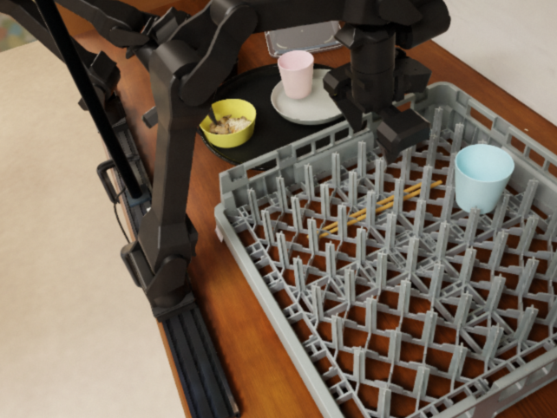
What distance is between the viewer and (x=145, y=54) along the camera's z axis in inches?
37.16

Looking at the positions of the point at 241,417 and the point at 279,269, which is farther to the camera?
the point at 279,269

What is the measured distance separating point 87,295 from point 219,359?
1176mm

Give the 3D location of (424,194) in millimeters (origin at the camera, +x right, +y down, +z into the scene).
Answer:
(239, -25, 882)

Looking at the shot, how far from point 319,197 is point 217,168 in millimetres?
220

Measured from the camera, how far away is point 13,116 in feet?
8.326

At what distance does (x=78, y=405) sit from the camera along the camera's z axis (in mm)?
1510

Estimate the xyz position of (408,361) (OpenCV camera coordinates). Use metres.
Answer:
(0.174, 0.206, 0.736)

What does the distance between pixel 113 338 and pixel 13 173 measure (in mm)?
1054

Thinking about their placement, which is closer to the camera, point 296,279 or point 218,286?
point 296,279

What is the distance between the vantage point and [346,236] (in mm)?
856

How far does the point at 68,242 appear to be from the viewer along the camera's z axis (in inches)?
76.12

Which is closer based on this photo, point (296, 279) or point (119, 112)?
point (296, 279)

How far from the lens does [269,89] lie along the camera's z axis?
118.4 centimetres

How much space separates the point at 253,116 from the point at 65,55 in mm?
435

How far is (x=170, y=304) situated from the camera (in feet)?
2.525

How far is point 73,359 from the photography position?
1.609 meters
